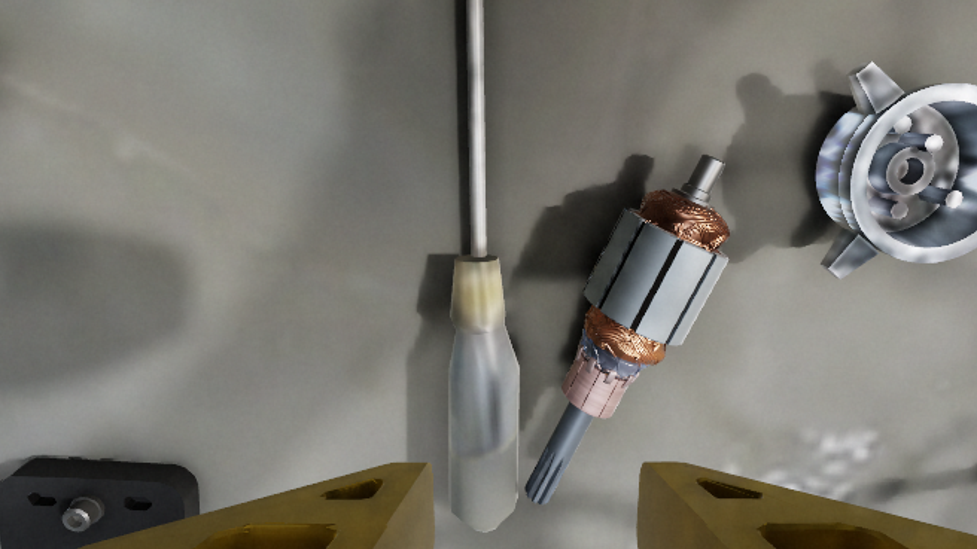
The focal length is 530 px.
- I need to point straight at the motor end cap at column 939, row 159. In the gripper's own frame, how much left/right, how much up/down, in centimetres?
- The in-plane displacement from the gripper axis to the motor end cap at column 939, row 159 amounts to 14.6 centimetres right and 3.2 centimetres up.
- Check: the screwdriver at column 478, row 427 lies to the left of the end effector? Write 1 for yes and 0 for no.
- 1
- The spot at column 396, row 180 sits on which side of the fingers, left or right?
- From what I can see, left.
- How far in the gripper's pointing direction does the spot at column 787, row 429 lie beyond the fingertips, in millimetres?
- 131 millimetres or so.
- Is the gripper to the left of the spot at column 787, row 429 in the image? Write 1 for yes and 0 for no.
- 1
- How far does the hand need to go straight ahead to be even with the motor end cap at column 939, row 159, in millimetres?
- The motor end cap at column 939, row 159 is 123 millimetres ahead.
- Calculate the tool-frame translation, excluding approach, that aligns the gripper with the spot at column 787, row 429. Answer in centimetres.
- The sideways and vertical offset from the gripper's axis to the spot at column 787, row 429 is 10.9 centimetres right and 8.0 centimetres down.
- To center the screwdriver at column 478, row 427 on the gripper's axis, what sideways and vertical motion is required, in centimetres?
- The gripper should go 1.5 centimetres left and 5.9 centimetres down.
